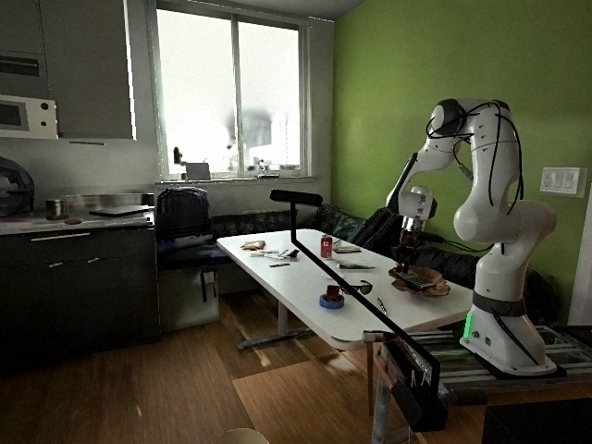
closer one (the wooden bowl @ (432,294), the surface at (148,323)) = wooden bowl @ (432,294)
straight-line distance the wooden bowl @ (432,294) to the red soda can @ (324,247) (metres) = 0.70
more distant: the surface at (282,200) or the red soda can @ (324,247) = red soda can @ (324,247)
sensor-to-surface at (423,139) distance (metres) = 2.39
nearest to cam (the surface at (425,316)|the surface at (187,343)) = surface at (425,316)
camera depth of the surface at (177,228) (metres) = 2.64
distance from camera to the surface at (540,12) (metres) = 1.66
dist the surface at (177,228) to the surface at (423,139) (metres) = 1.90
